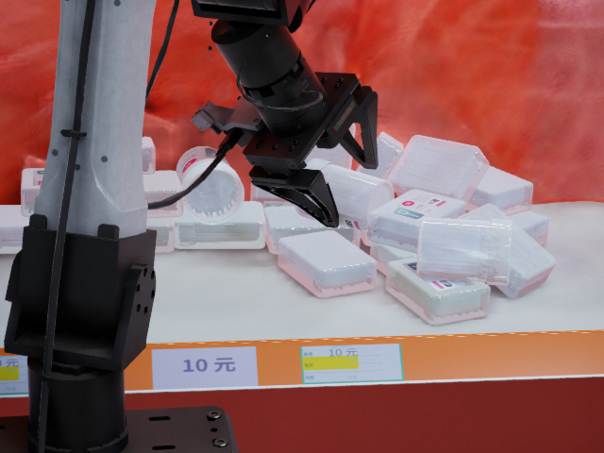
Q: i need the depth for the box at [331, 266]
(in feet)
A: 4.3
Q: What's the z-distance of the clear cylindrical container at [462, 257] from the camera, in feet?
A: 4.2
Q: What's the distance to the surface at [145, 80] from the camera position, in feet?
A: 3.4
